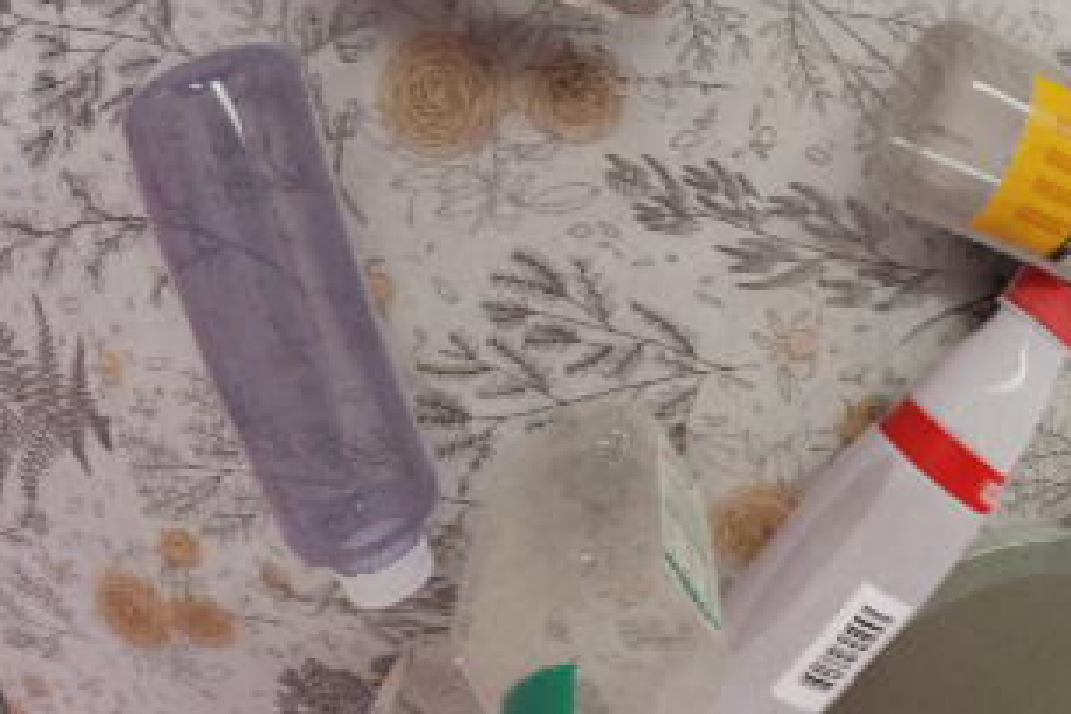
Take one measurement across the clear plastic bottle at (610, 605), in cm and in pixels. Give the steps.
Physical span ≈ 6.5 cm
Edge pixels: (455, 605), (720, 605)
Apparent span = 720 - 455 = 265 px
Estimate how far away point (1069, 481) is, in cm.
27.4
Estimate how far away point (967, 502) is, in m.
0.221
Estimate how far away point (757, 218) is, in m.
0.231
